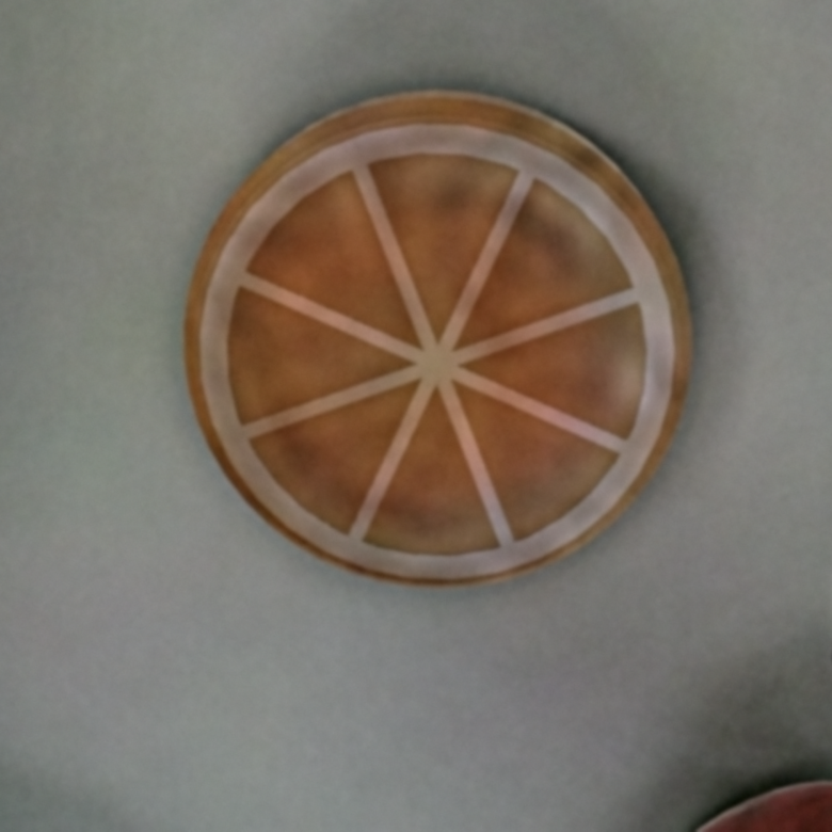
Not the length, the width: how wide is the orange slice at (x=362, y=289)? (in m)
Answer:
roughly 0.055 m
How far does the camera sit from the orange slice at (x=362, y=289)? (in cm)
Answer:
13.9 cm or so.
